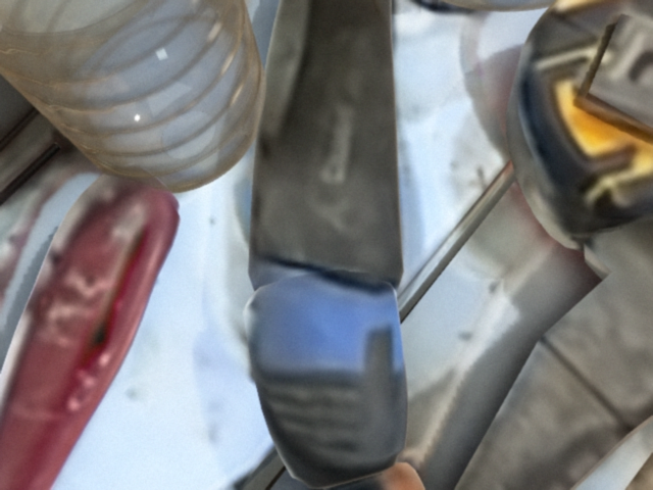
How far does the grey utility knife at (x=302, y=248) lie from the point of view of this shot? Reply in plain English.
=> Looks like 191 millimeters.
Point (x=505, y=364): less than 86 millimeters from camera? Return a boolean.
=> false
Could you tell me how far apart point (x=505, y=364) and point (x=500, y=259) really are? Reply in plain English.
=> roughly 31 millimeters
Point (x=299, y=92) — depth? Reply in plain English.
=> I'd say 210 millimeters.
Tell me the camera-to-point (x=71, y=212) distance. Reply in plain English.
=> Looks like 209 millimeters.
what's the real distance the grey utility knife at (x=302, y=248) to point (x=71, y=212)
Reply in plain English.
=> That's roughly 69 millimeters.
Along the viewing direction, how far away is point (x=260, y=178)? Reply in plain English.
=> Close to 205 millimeters.
